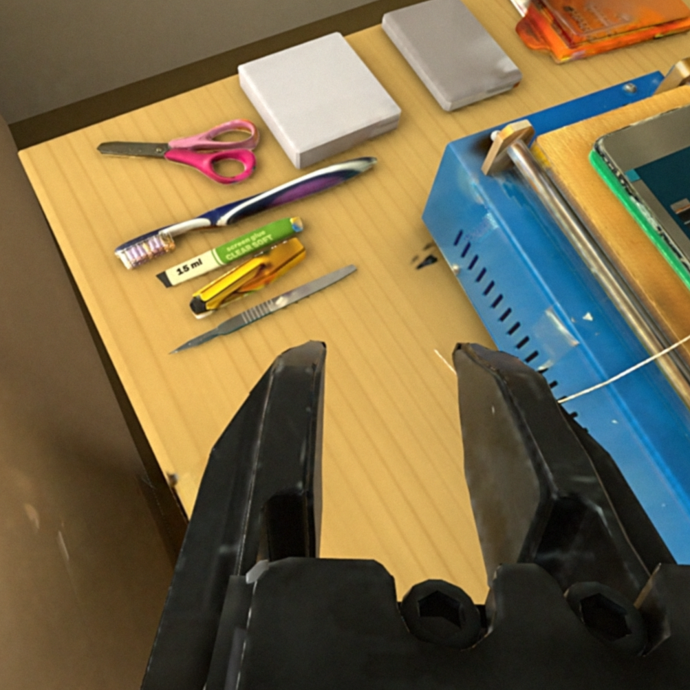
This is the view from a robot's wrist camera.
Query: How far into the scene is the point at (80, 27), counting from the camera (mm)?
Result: 1191
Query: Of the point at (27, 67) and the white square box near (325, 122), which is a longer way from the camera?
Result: point at (27, 67)
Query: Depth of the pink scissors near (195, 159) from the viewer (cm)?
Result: 37.2
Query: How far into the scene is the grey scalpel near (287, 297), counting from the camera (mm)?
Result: 342
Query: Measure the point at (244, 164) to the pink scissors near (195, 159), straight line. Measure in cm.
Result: 3.6
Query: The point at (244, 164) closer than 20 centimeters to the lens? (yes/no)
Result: No
